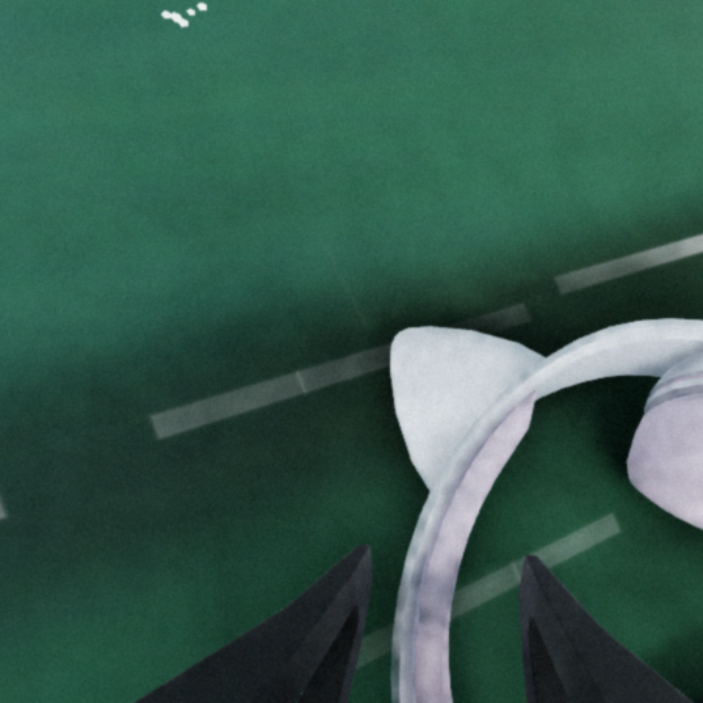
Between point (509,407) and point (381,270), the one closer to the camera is point (509,407).
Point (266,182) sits 7in from the camera.
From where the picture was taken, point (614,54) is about 8in away.
